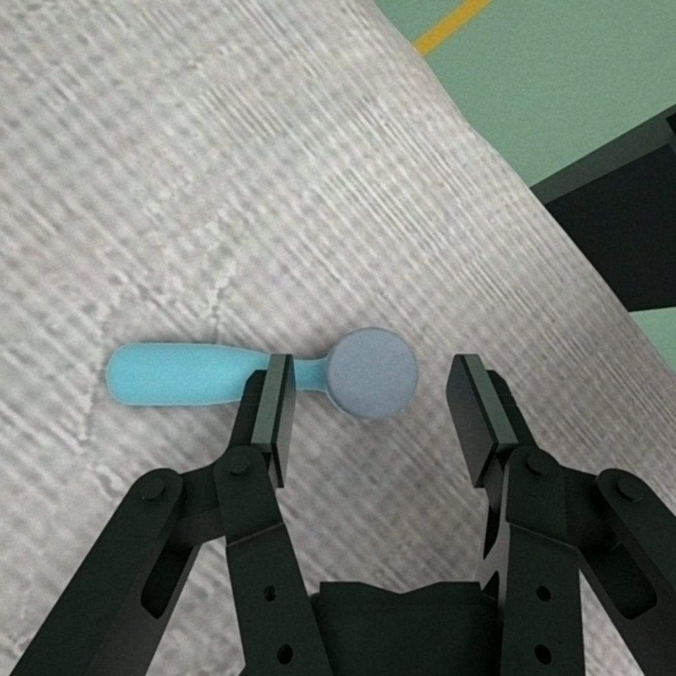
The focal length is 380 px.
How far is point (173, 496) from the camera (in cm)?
8.5
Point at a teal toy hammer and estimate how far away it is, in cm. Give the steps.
Position in the image: (154, 381)
Edges: (188, 344), (188, 404)
Apparent size = 404 - 344 = 60 px
Real size ~ 2.5 cm
Depth = focal length * real size / apparent size = 380 * 2.5 / 60 = 15.8 cm
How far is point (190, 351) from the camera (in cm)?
15.3
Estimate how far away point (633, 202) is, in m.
0.315
